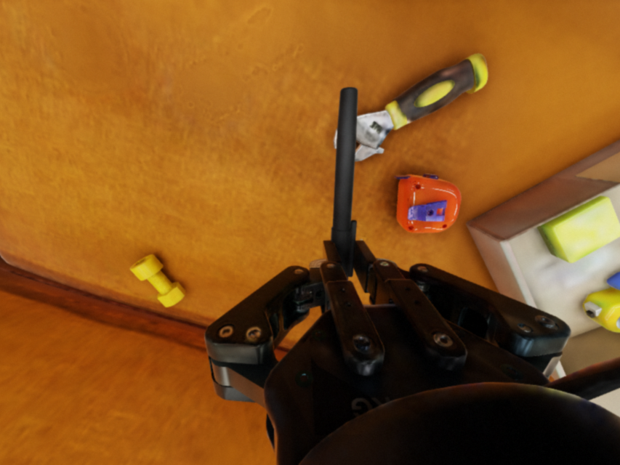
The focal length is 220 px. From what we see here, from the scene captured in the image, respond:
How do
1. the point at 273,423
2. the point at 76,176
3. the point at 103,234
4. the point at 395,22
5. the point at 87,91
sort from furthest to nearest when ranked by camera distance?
the point at 103,234 > the point at 76,176 > the point at 87,91 > the point at 395,22 > the point at 273,423

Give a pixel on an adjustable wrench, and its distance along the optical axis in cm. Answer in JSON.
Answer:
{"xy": [415, 109], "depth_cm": 19.5}

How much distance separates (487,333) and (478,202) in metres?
0.200

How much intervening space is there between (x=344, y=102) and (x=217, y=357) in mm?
138

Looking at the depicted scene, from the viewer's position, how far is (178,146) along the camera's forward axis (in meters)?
0.231

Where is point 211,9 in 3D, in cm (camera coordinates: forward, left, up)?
(18.9, 8.4, 18.9)

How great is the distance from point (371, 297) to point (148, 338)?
289 millimetres

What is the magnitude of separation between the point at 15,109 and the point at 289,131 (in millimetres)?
276

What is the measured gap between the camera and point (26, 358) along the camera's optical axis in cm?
22.1

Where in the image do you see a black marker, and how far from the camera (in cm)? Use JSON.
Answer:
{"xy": [346, 153], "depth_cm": 13.6}

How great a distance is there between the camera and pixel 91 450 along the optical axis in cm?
19.5

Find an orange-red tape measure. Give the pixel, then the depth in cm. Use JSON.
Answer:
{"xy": [414, 209], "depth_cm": 21.1}

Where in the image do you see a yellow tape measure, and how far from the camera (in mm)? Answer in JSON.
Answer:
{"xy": [609, 302], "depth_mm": 258}

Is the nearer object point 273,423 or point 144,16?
point 273,423

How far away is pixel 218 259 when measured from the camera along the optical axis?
0.283 metres

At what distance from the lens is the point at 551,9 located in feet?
0.621

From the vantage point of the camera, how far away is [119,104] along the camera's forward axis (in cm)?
21.7

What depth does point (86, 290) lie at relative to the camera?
0.324 meters

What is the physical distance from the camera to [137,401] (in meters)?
0.225

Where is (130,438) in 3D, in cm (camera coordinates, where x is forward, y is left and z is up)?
(20.7, 16.7, -19.1)

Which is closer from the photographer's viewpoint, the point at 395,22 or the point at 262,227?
the point at 395,22
